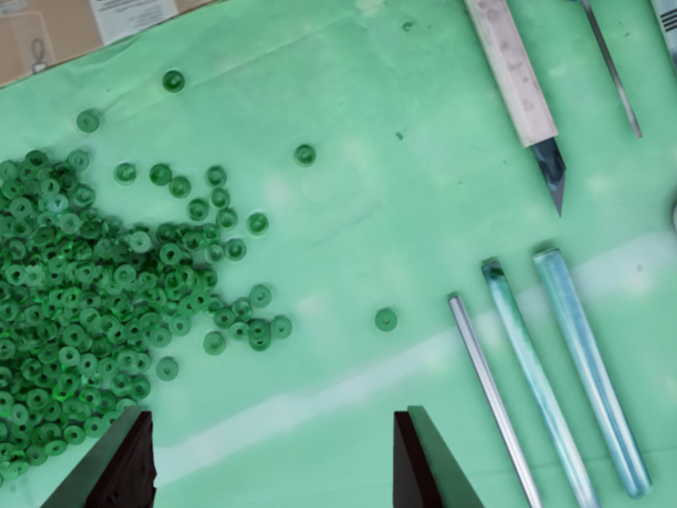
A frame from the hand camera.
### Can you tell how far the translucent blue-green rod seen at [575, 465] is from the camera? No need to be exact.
Estimated at 36 cm.

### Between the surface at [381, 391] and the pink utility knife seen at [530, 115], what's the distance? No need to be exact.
About 14 cm.

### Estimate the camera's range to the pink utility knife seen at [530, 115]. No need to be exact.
35 cm or so.

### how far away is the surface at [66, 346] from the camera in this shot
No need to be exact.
34 cm or so.

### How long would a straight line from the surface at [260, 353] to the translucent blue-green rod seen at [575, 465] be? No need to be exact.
Best guess: 15 cm.

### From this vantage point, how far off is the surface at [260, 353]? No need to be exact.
Maybe 36 cm.

